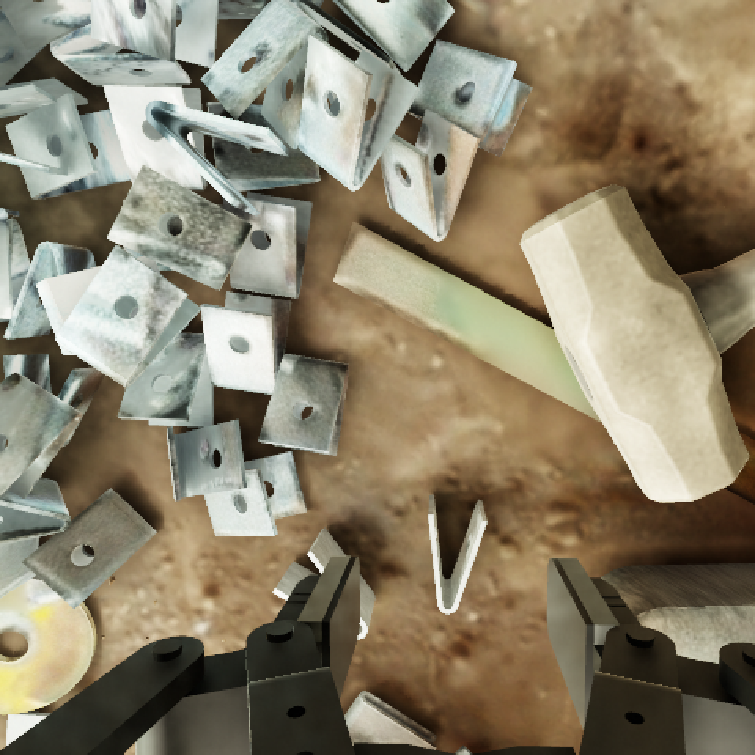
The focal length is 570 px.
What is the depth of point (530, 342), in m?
0.249
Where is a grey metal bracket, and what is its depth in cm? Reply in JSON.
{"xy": [466, 557], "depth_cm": 24.0}
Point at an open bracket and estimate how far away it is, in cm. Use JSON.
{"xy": [145, 220], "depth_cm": 20.3}
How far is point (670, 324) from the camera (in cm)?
20.0
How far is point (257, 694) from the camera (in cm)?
8.1
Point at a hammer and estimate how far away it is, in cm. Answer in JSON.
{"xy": [634, 368], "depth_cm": 20.3}
